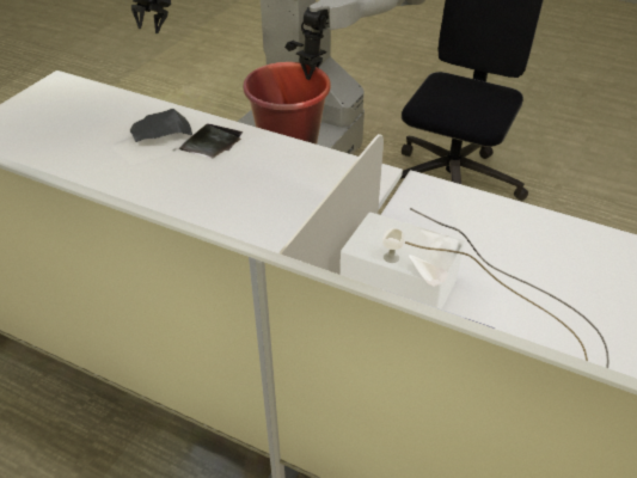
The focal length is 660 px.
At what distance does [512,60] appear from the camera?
286.5 cm

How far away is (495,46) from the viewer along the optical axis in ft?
9.403

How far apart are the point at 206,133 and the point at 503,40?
1456 mm

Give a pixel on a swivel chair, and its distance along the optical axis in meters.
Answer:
(435,111), 2.819 meters

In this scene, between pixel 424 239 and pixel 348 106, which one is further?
pixel 348 106

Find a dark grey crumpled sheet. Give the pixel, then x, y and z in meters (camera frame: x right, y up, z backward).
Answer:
(176, 121), at (-0.463, 0.384, -2.149)

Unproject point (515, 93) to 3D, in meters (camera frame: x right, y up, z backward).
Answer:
(0.892, 0.657, -2.940)

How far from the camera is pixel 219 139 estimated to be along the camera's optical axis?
2130 mm

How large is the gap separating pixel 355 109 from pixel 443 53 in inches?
19.05

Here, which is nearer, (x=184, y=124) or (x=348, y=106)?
(x=184, y=124)

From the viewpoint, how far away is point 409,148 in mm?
3337

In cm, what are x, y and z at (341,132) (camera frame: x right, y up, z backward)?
(10.8, 50.6, -309.7)

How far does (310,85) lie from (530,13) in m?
1.048

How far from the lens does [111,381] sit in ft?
6.235

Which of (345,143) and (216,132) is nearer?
(216,132)

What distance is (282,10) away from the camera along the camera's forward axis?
2.683 meters

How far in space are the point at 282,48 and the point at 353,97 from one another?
466mm

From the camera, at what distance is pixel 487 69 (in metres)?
2.941

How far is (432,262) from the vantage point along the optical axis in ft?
4.896
